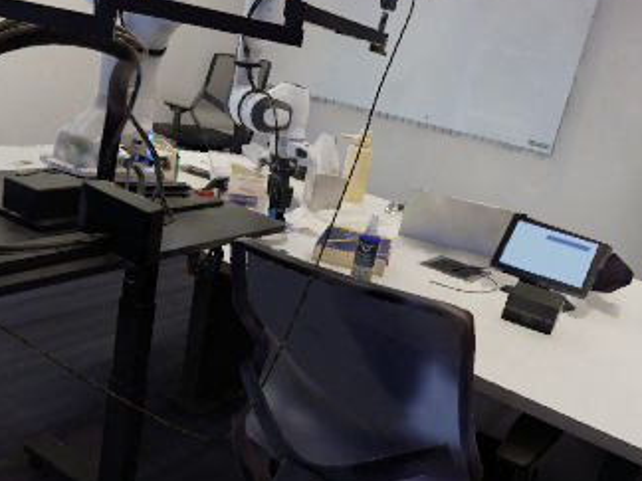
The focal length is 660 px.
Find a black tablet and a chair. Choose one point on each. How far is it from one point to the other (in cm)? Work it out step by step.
Black tablet: at (532, 238), depth ≈ 175.3 cm
Chair: at (333, 396), depth ≈ 115.2 cm
Gap across the image ≈ 60.4 cm
Depth gap = 175.3 - 115.2 = 60.1 cm
Distance = √(gap across the image² + depth gap²) = √(60.4² + 60.1²) = 85.2 cm
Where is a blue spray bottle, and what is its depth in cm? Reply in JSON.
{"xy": [363, 264], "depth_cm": 145.0}
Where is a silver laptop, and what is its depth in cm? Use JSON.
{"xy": [472, 220], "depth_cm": 192.4}
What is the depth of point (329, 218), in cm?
205.2
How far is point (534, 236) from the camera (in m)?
1.754
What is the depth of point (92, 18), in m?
0.637
